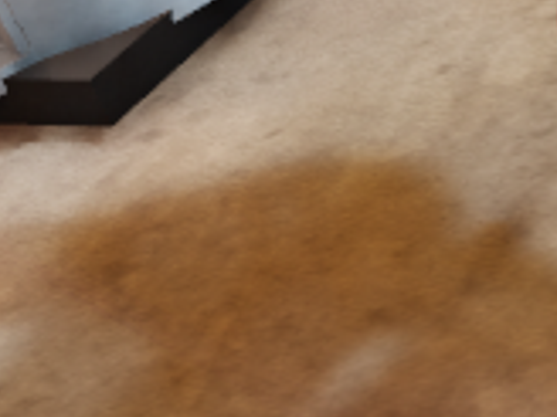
Of the two, the point at (28, 55) and the point at (388, 164), the one nearest the camera is the point at (388, 164).
The photo places the point at (290, 211) at a depth of fifty-nine centimetres.
In this image, the depth of the point at (178, 269) is roughly fifty-eight centimetres.
distance from the point at (290, 211) to the point at (388, 164) is roughly four centimetres
The point at (358, 174) appears at a camera distance of fifty-nine centimetres.
The camera sees the point at (266, 323) at a depth of fifty-three centimetres.
A straight line from the point at (178, 269) to the point at (283, 364) would be eight centimetres long.
The camera sees the point at (283, 364) at a depth of fifty-one centimetres.
